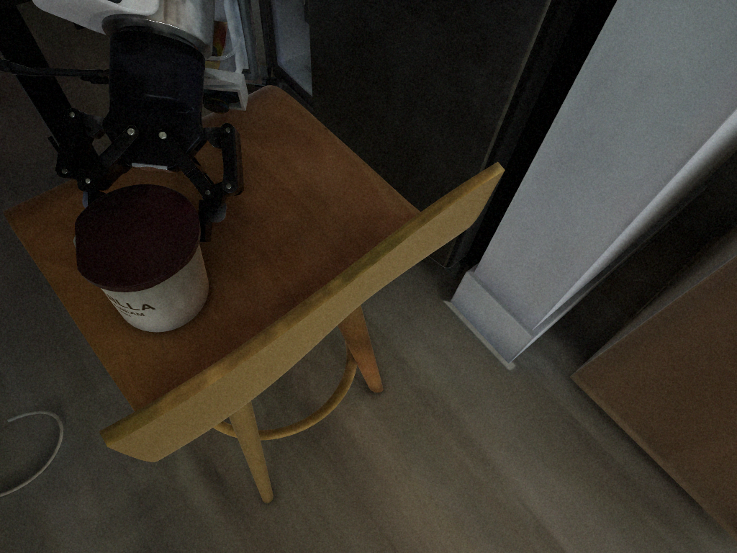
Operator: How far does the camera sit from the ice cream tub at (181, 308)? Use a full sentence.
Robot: The image puts the ice cream tub at (181, 308) at a depth of 0.390 m.
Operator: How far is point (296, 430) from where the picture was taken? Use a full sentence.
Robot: The camera depth at point (296, 430) is 0.756 m.
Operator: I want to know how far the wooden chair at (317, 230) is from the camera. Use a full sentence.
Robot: The wooden chair at (317, 230) appears at a camera distance of 0.487 m.
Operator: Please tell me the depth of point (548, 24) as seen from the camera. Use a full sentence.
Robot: From the viewpoint of this photo, point (548, 24) is 0.585 m away.
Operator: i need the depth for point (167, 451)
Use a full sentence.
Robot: The camera depth at point (167, 451) is 0.304 m.
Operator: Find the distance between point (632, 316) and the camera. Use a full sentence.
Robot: From the viewpoint of this photo, point (632, 316) is 1.161 m away.
